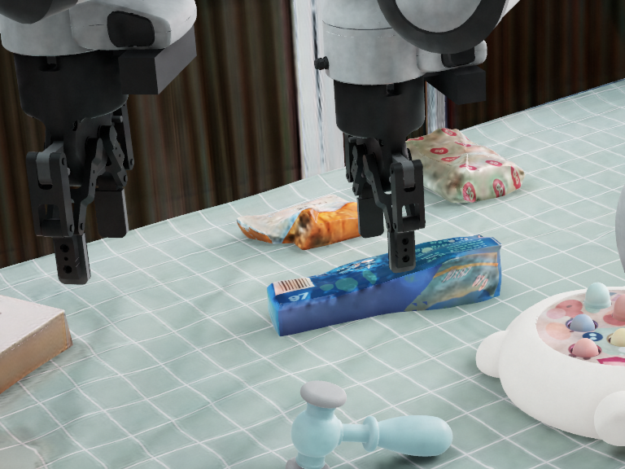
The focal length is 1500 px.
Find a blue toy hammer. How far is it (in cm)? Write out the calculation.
Location: (401, 432)
Edges: (292, 425), (448, 425)
Size in the image = 448 − 292 = 156 px
Actual size ≈ 12.2 cm
Depth = focal length × actual size / size in the image = 1500 × 12.2 / 156 = 117.3 cm
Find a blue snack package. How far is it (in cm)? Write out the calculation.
Location: (334, 293)
Edges: (267, 303), (501, 264)
Size in the image = √((501 − 267)² + (303 − 264)²) = 237 px
Actual size ≈ 22.0 cm
Depth = focal length × actual size / size in the image = 1500 × 22.0 / 237 = 139.2 cm
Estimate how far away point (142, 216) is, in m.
1.778
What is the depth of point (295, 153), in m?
1.839
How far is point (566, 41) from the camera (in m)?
2.169
